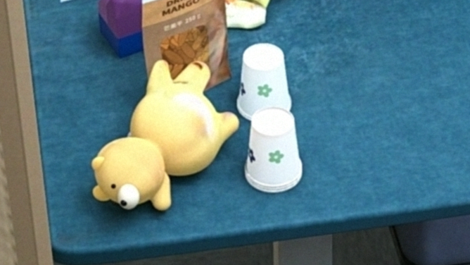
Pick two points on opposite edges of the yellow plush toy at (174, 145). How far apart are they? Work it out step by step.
Physical size ≈ 11.8 cm
Opposite edges: (131, 118), (206, 166)
Size in the image = √((206 - 131)² + (166 - 118)²) = 89 px
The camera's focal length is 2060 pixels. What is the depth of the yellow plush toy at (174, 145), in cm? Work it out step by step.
Depth = focal length · physical size / size in the image = 2060 · 11.8 / 89 = 273.1 cm
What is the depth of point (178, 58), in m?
2.821
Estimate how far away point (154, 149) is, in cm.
266.5
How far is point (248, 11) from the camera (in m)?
2.986
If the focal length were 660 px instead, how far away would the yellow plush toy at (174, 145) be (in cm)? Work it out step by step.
Depth = focal length · physical size / size in the image = 660 · 11.8 / 89 = 87.5 cm
